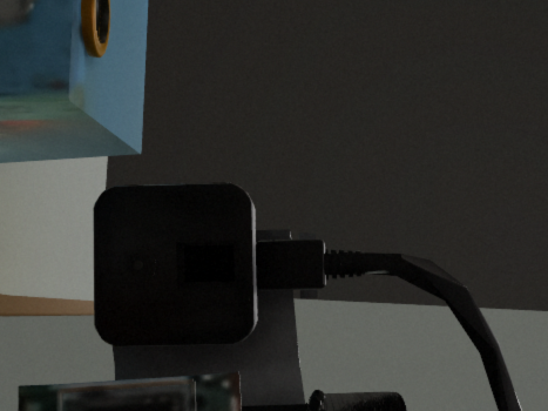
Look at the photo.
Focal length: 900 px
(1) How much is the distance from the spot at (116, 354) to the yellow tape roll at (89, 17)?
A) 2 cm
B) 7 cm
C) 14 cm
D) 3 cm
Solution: C
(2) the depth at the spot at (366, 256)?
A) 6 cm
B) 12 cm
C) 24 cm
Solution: C
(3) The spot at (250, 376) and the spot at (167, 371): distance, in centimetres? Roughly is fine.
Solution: 2 cm
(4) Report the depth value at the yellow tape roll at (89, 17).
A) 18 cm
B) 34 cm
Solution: B
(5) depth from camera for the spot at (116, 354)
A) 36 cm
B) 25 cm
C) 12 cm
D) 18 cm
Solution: B
